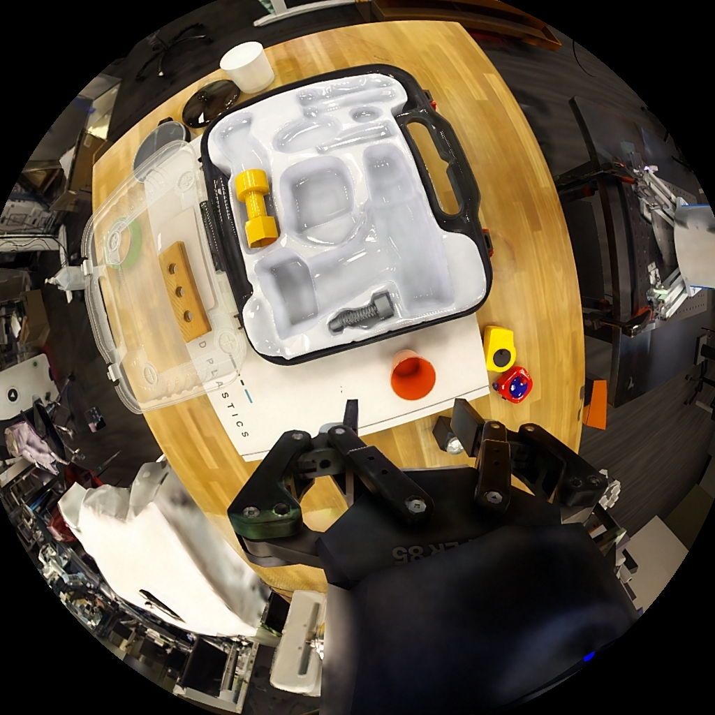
depth from camera for the red tape measure at (510, 382)
I need it in cm.
Answer: 36.8 centimetres from the camera.
Taking depth into account, what's the distance between the white mug at (246, 81) and the grey toy bolt at (382, 310)? I need it in cm.
Answer: Around 46.3 centimetres.
Work out how far the grey toy bolt at (382, 310) is from the camera's viewpoint. I need it in cm.
Answer: It's 20.4 centimetres away.
Point (327, 482) farther than the orange cup at (417, 385) by? I need it in cm.
Answer: I'd say 20.3 centimetres.
In the actual world, the orange cup at (417, 385) is how far from the brown wooden block at (175, 256)? I need it in cm.
Answer: Straight line: 29.8 centimetres.
depth from camera for the brown wooden block at (175, 256)
I need it in cm.
Answer: Its depth is about 23.3 centimetres.
